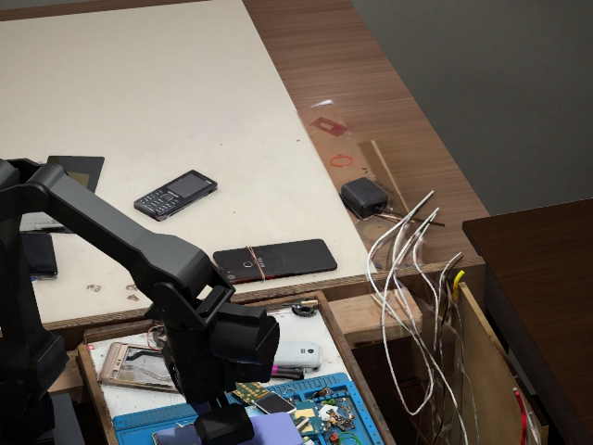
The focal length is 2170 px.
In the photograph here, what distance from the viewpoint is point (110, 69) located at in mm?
3431

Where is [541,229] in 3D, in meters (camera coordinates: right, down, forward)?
(0.349, 0.010, 3.086)

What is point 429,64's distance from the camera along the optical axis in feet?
13.040

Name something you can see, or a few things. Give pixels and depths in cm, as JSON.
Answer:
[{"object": "black keypad phone", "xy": [175, 189], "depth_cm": 313.6}, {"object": "blue repair mat", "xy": [367, 438], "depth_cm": 272.6}, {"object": "black power adapter", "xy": [359, 190], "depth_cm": 314.9}, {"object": "light grey phone", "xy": [294, 350], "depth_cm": 284.3}]

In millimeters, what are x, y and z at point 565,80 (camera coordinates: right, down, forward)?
(508, -268, 4089)

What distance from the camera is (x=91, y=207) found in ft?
8.017

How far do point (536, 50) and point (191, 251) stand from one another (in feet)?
5.641

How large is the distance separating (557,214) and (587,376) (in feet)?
1.161

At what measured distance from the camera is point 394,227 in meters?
3.077

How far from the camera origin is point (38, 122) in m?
3.290

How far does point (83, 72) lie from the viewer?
3420mm

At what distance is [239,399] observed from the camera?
2781mm

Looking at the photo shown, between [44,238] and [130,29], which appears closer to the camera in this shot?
[44,238]

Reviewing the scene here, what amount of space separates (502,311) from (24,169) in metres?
0.791

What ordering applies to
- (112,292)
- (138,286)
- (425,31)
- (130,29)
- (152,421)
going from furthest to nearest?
(425,31) → (130,29) → (112,292) → (152,421) → (138,286)

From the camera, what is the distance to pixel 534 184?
4.220m

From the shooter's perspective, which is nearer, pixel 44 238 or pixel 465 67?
pixel 44 238

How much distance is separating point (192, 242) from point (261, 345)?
0.638 m
